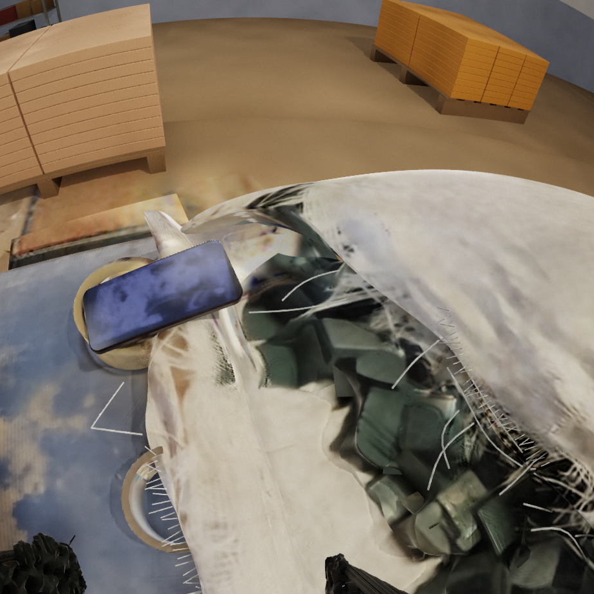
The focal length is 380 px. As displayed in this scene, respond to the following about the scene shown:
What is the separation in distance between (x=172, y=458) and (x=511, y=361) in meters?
0.29

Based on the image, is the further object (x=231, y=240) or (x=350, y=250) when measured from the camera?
(x=231, y=240)

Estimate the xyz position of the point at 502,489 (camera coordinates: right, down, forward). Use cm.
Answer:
(18.0, 15.9, 26.6)

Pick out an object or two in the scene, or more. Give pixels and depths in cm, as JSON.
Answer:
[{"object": "phone", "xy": [129, 302], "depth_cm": 32.9}]

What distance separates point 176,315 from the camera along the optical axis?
1.046ft

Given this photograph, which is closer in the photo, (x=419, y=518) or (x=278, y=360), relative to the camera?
(x=419, y=518)

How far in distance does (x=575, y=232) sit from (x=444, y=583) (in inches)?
13.98

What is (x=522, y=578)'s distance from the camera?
0.19 m

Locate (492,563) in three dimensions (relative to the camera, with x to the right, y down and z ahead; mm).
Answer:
(162, 206, 225)

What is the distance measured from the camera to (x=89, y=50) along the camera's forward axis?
3.675ft

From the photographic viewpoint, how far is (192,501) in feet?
0.76

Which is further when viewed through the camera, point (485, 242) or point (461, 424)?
point (485, 242)

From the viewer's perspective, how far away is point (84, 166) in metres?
1.49

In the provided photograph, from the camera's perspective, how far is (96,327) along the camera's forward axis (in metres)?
0.32

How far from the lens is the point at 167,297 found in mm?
329

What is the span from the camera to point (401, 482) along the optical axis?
12.45 inches

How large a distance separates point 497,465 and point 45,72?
1764 mm

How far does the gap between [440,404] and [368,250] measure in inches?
6.02
